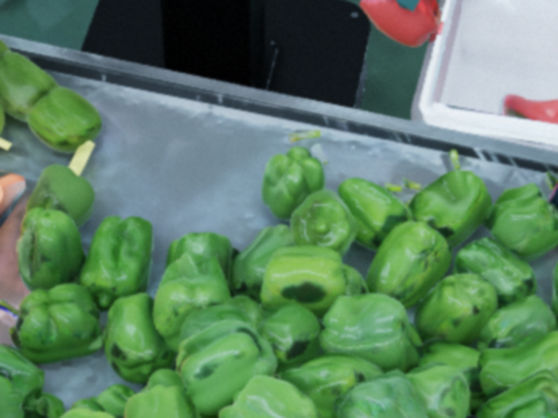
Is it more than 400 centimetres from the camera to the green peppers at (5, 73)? No
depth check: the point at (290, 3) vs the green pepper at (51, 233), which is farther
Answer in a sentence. It would be the point at (290, 3).
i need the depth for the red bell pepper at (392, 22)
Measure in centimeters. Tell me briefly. Maybe 183 centimetres.
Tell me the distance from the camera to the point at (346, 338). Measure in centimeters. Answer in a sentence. The camera is 177 centimetres from the point at (346, 338).
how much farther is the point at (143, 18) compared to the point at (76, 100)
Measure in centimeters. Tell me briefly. 74 centimetres farther.
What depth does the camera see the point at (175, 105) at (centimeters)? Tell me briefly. Around 211 centimetres.
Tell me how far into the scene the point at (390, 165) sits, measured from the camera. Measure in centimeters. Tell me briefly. About 205 centimetres from the camera.
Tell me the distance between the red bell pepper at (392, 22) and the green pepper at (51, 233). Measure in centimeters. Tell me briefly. Looks like 45 centimetres.
